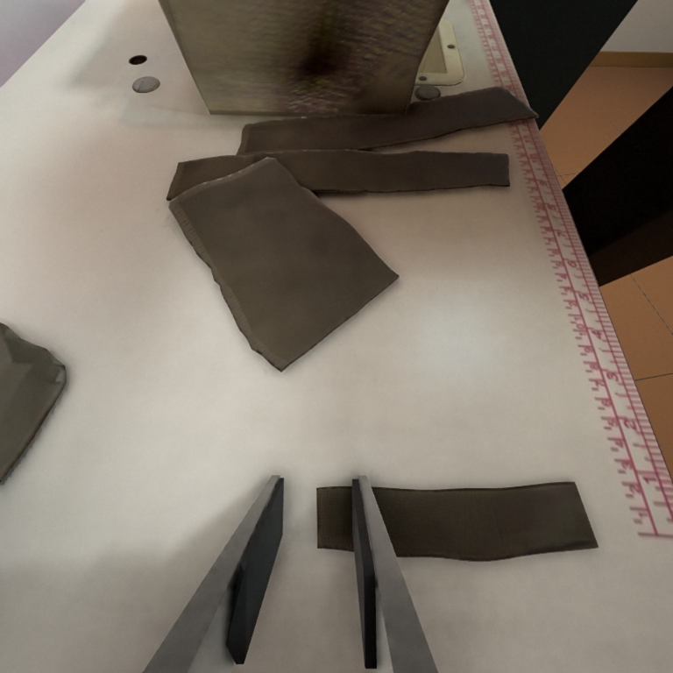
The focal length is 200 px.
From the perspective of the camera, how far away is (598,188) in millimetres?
292

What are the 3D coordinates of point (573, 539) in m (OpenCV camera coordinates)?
(0.107, 0.092, 0.090)

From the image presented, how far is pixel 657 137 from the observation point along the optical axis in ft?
0.780

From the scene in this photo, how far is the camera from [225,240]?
0.138 meters

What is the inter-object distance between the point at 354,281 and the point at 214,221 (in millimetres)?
108

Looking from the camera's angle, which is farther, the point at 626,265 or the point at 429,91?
the point at 626,265

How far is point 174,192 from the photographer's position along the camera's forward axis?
0.154 metres

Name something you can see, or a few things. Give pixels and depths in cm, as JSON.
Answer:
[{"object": "dark fabric strip", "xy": [560, 528], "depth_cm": 9.1}]

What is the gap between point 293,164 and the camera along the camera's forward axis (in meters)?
0.158

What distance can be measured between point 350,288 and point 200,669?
135mm

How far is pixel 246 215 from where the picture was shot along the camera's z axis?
0.141 meters

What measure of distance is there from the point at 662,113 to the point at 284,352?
51.2 centimetres

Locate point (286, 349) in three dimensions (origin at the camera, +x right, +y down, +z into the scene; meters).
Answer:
(-0.029, 0.007, 0.116)

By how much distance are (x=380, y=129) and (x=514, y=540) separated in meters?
0.290

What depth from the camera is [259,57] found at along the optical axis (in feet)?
0.506

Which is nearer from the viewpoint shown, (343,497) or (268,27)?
(343,497)

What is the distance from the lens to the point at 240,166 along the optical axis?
0.158 m

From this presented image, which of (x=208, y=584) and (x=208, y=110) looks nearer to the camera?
(x=208, y=584)
